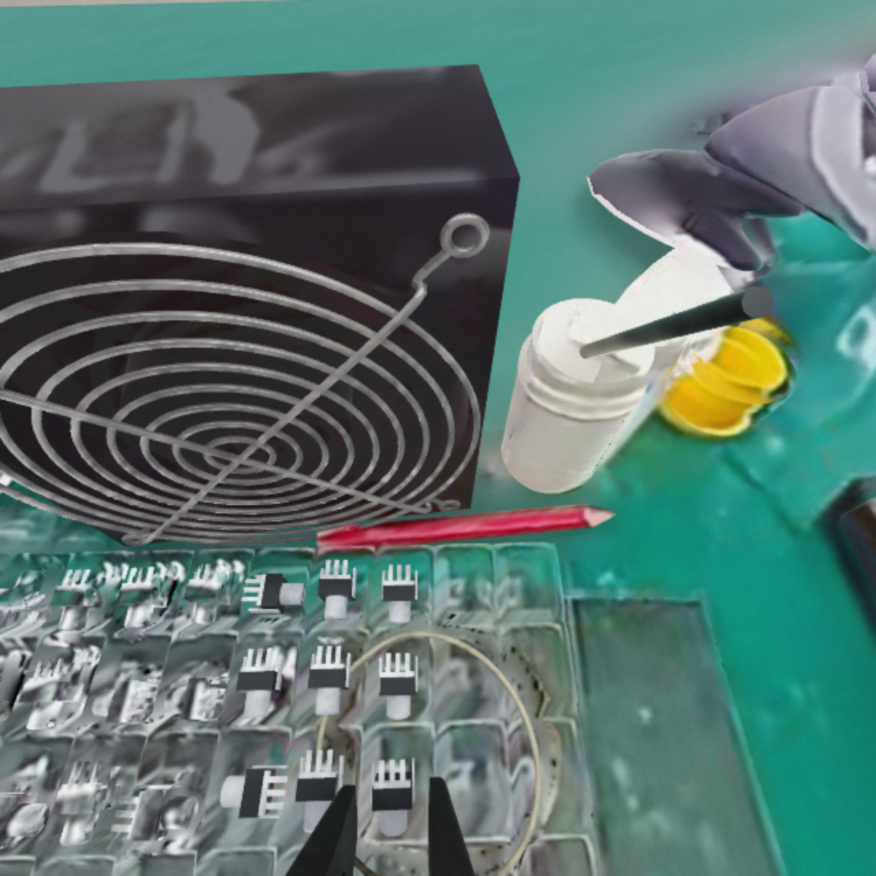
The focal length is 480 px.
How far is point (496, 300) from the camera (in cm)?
8.9
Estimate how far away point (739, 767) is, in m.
0.129
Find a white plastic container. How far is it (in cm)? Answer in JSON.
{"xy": [568, 438], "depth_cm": 14.0}
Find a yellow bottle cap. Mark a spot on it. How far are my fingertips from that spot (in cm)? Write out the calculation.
Where the fingertips would meet: at (393, 803), depth ≈ 11.1 cm
Yellow bottle cap: at (730, 401), depth ≈ 17.0 cm
Forward = object depth − fingertip depth = 17.0 − 11.1 = 5.9 cm
Right of the fingertips ≈ 11.5 cm
Down from the fingertips ≈ -9.8 cm
Total distance = √(forward² + right² + down²) = √(5.9² + 11.5² + (-9.8)²) = 16.2 cm
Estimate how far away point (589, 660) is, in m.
0.143
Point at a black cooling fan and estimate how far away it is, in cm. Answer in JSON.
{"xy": [216, 255], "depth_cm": 6.7}
